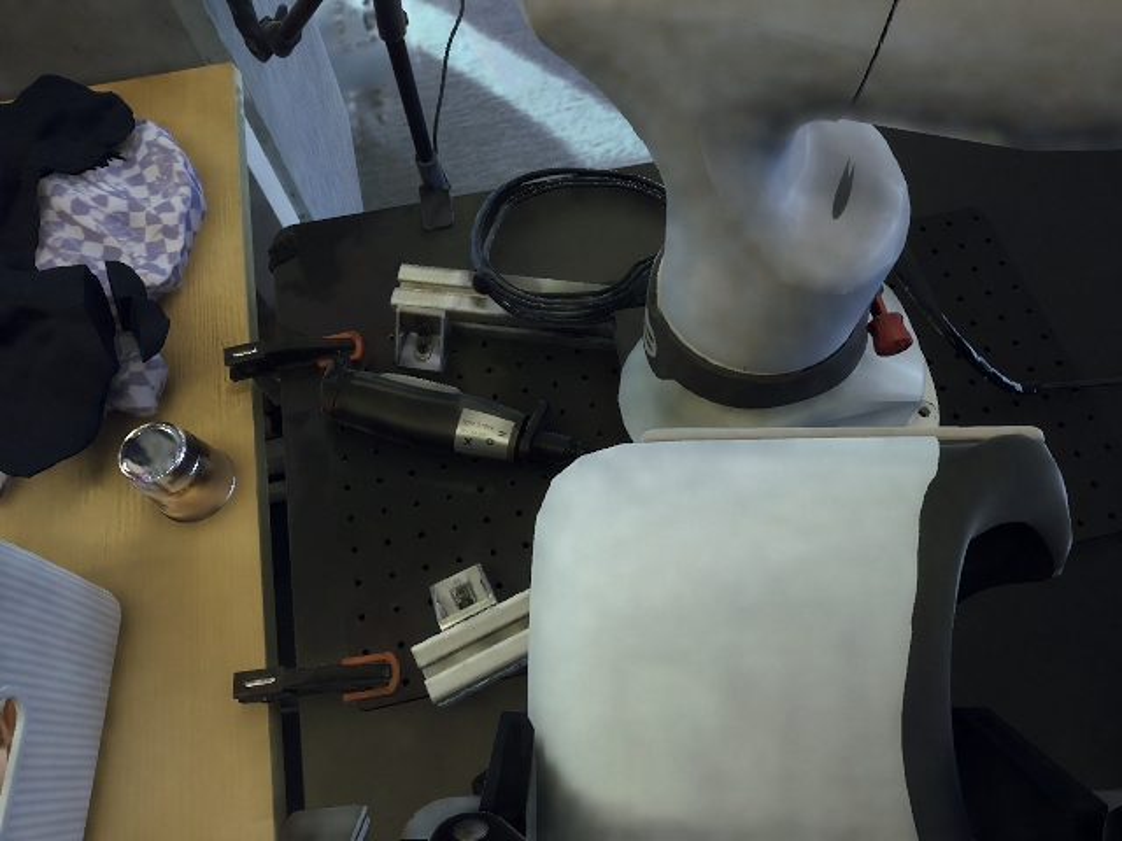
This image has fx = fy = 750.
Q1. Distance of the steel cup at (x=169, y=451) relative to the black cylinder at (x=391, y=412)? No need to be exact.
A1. ~16 cm

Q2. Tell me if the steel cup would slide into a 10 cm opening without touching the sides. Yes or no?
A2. Yes

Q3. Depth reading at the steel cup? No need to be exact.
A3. ~54 cm

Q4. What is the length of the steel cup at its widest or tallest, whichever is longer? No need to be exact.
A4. ~9 cm

